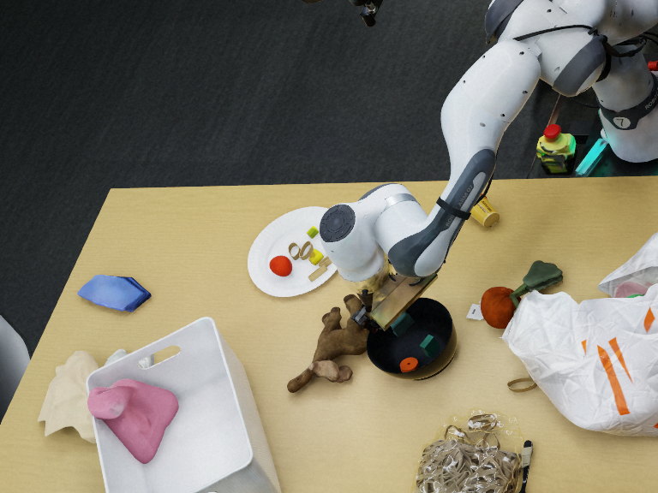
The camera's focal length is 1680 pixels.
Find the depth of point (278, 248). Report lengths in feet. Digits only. 11.4
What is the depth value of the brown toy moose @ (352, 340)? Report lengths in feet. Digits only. 10.4
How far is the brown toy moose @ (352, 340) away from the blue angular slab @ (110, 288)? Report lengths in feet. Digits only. 2.1
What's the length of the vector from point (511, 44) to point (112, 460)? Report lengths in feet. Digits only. 3.6
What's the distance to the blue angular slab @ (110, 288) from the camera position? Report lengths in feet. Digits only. 11.8
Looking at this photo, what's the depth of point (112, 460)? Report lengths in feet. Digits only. 10.3
